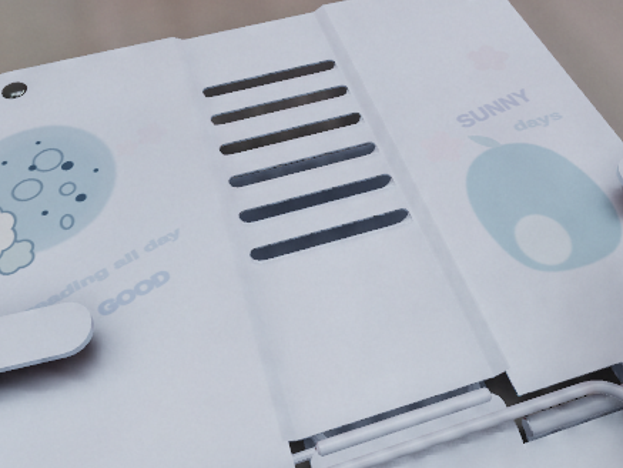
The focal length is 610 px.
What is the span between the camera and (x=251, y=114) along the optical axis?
0.816 ft

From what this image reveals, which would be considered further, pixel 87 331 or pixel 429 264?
pixel 429 264

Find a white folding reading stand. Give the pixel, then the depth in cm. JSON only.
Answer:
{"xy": [535, 276], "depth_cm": 17.2}

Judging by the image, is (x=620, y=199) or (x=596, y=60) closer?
(x=620, y=199)

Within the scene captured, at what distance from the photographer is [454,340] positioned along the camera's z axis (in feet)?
0.54

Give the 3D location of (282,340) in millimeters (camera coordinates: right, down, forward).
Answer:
(-8, 30, 168)

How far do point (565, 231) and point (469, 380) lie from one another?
0.06 m

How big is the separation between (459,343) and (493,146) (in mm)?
75

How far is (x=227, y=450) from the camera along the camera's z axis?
0.487ft

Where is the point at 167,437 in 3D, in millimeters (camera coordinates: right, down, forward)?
(-36, 51, 151)

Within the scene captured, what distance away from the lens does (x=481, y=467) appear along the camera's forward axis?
0.472 feet

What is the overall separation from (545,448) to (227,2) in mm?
250

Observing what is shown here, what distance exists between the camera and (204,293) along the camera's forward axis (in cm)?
17.7

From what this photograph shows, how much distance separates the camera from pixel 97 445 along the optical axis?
0.15 metres

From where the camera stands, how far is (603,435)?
146 mm

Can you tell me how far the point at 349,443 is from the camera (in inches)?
5.80

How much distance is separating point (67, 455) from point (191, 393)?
0.108ft

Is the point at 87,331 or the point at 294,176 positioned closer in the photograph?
the point at 87,331
